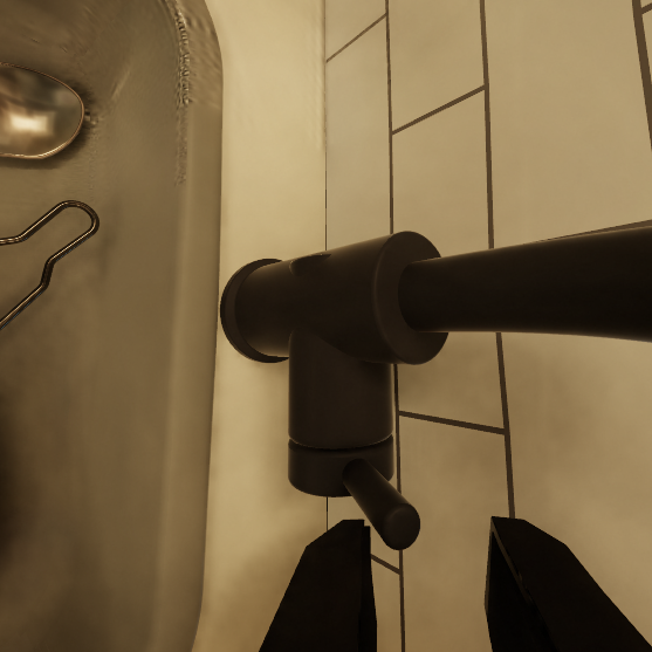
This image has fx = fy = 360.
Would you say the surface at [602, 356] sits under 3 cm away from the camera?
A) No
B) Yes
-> A
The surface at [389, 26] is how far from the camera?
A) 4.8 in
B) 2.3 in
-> A
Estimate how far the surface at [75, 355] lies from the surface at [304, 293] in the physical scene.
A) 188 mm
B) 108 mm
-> B
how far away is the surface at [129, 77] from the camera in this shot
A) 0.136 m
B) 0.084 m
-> A
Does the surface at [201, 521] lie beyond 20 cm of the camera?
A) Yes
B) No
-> B
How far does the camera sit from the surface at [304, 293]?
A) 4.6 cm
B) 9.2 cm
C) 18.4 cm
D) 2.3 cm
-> B
